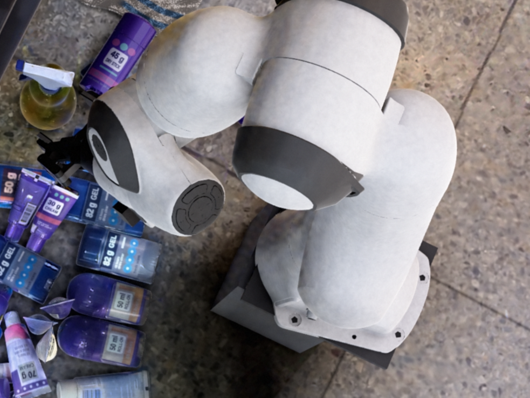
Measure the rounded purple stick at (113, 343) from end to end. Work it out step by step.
True size ~ 6.7 cm
Edges: (95, 340), (143, 350)
Size in pixels = sqrt((143 - 95)**2 + (350 - 340)**2) = 49 px
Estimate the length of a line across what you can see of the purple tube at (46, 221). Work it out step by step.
True size ~ 9.7 cm
Edges: (30, 250), (66, 190)
Size in pixels = sqrt((66 - 30)**2 + (250 - 190)**2) = 70 px
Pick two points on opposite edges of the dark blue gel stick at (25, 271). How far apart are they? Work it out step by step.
True size ~ 6.0 cm
Edges: (16, 291), (35, 252)
Size in pixels = sqrt((35 - 16)**2 + (291 - 252)**2) = 43 px
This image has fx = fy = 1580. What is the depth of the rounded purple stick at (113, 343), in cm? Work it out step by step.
Distance = focal length * true size / size in pixels = 1580 * 6.7 / 49 = 216.0 cm
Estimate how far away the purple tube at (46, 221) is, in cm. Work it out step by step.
Distance = focal length * true size / size in pixels = 1580 * 9.7 / 70 = 218.9 cm
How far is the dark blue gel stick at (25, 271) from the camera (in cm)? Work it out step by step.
Distance = focal length * true size / size in pixels = 1580 * 6.0 / 43 = 220.5 cm
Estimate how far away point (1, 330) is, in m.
2.168
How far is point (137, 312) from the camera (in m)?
2.179
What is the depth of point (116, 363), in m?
2.173
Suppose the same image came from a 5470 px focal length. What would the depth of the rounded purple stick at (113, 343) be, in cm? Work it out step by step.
Distance = focal length * true size / size in pixels = 5470 * 6.7 / 49 = 747.9 cm
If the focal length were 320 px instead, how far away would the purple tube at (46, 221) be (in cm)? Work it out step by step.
Distance = focal length * true size / size in pixels = 320 * 9.7 / 70 = 44.3 cm
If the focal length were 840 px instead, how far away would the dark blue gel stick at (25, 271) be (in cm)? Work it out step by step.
Distance = focal length * true size / size in pixels = 840 * 6.0 / 43 = 117.2 cm
